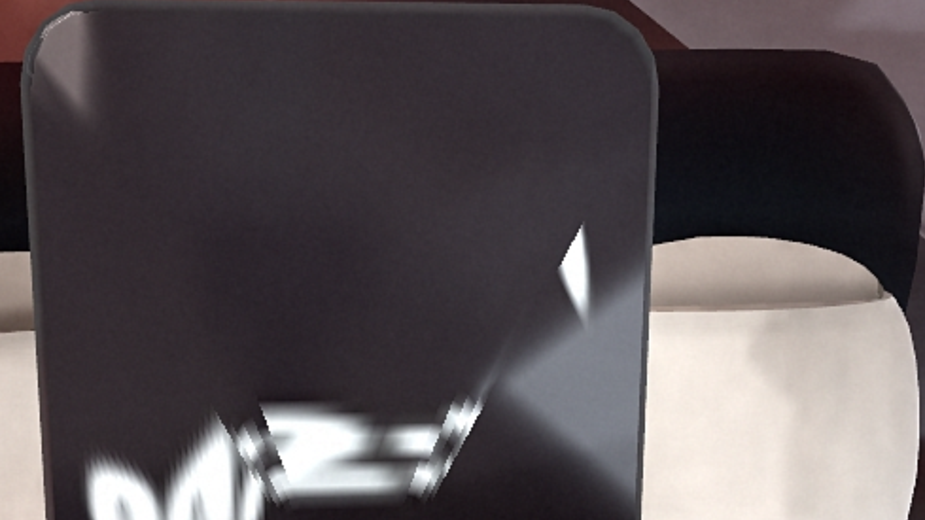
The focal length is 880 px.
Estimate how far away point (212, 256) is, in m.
0.099
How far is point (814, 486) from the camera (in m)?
0.220
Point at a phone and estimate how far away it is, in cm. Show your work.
Pixel: (373, 286)
Edge pixels: (39, 419), (644, 419)
Size in pixels = 644 - 39 = 605 px
Actual size ~ 7.1 cm
Depth = focal length * actual size / size in pixels = 880 * 7.1 / 605 = 10.3 cm
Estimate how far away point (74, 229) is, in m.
0.098
